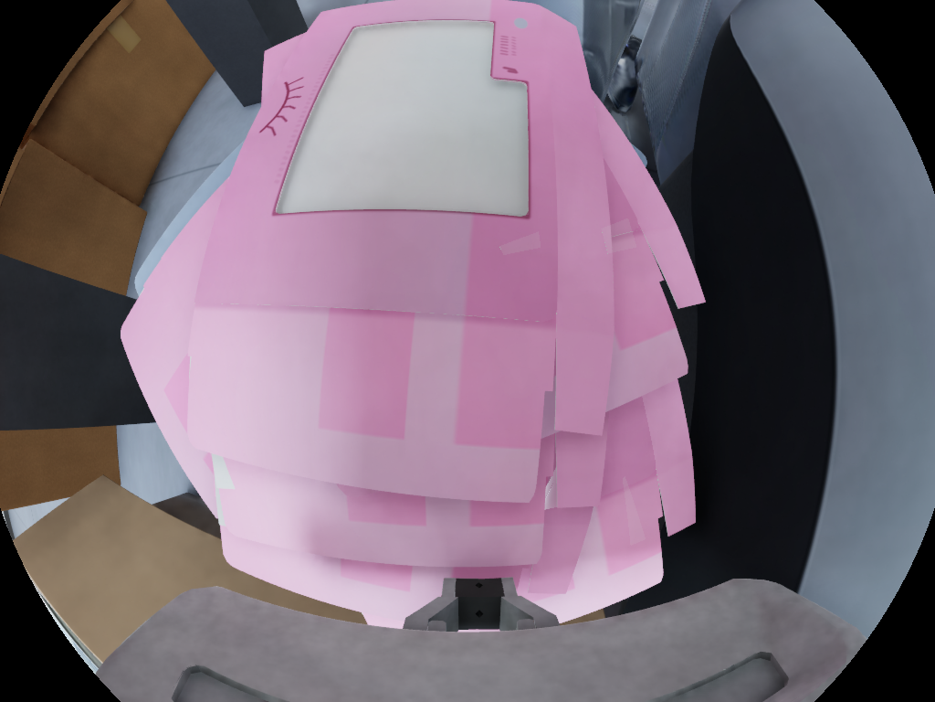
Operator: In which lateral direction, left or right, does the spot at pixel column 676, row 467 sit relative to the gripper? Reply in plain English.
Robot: Relative to my fingers, the spot at pixel column 676, row 467 is on my right.
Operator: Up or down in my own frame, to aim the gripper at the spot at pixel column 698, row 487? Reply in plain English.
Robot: To aim directly at the spot at pixel column 698, row 487, the end effector must shift, in its own frame, up.
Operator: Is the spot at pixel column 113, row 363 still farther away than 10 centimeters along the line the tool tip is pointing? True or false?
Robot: false
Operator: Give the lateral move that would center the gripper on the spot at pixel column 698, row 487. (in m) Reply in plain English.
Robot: The left/right gap between the gripper fingers and the spot at pixel column 698, row 487 measures 0.126 meters to the right.
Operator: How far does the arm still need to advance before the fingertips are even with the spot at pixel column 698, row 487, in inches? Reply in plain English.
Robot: Along where the gripper points, the separation between its tips and the spot at pixel column 698, row 487 is 1.0 inches.
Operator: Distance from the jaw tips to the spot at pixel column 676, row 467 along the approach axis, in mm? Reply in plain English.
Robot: Looking down the gripper's axis, the fingertips are behind the spot at pixel column 676, row 467 by 13 millimeters.
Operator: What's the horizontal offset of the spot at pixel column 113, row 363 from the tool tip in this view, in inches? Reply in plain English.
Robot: The sideways correction needed to align the end effector with the spot at pixel column 113, row 363 is 14.9 inches to the left.
